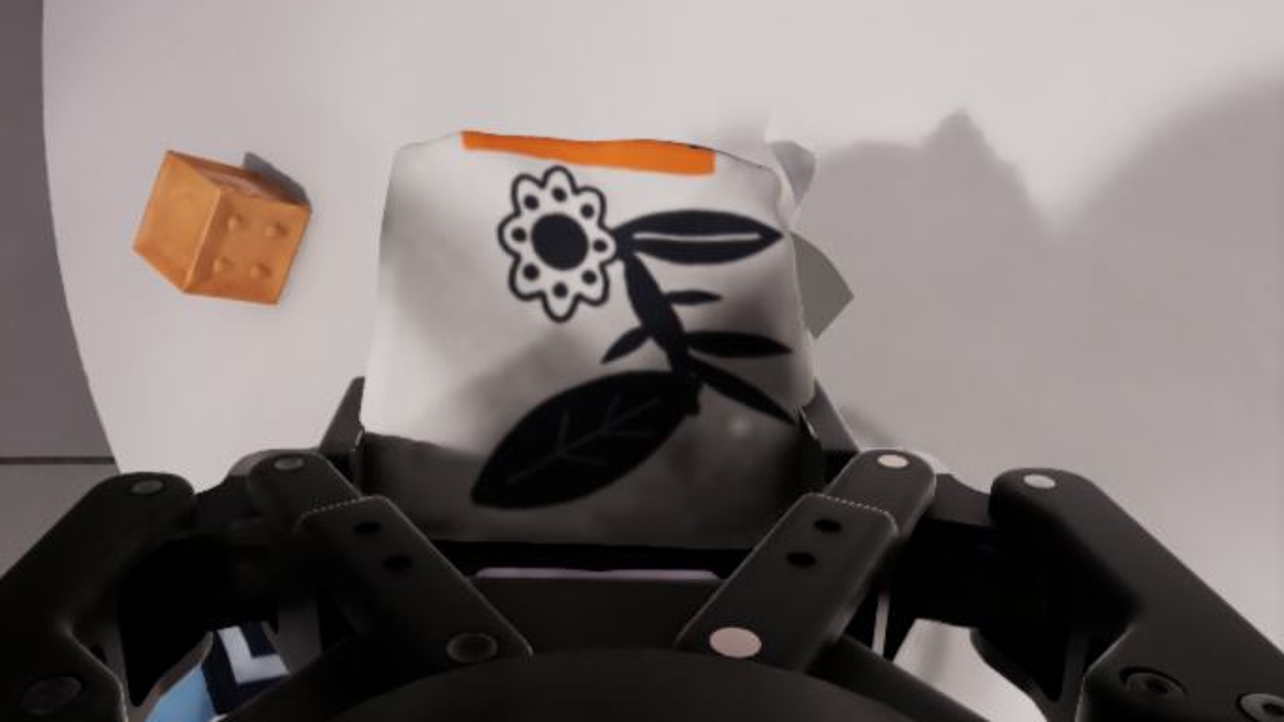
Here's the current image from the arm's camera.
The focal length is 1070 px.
Estimate the small orange cube at 202,213's real width, not how big it looks in the image.
[A] 0.042 meters
[B] 0.074 meters
[C] 0.024 meters
[B] 0.074 meters
Looking at this photo, what's the depth of the small orange cube at 202,213?
[A] 0.310 meters
[B] 0.501 meters
[C] 0.809 meters
[B] 0.501 meters
